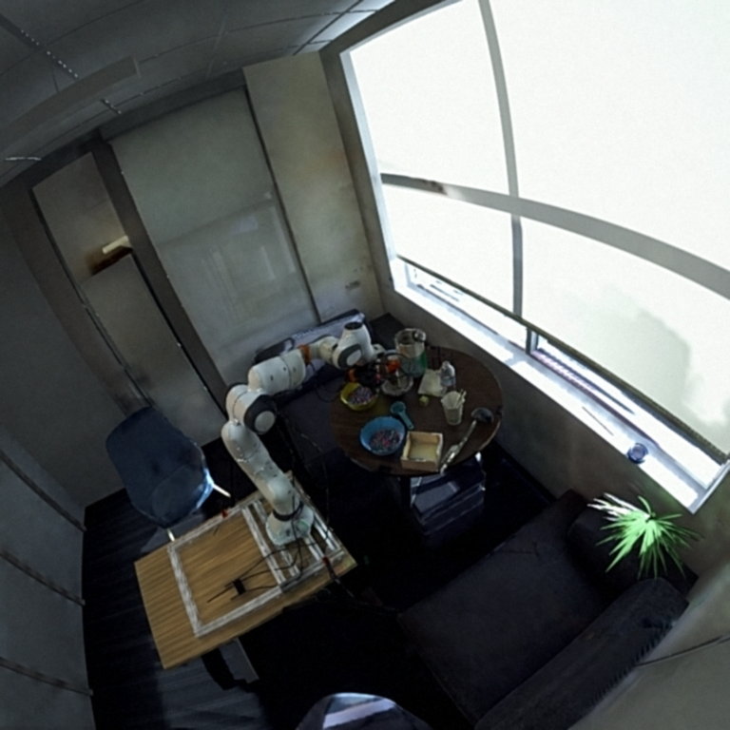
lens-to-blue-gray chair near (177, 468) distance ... 2.56 m
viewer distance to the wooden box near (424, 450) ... 1.37 m
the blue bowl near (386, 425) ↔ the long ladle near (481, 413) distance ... 0.38 m
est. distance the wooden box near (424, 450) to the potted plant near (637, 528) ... 0.91 m
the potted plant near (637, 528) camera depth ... 1.01 m
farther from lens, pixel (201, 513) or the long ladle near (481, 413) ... pixel (201, 513)
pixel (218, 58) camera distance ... 1.38 m
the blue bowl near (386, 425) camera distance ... 1.47 m
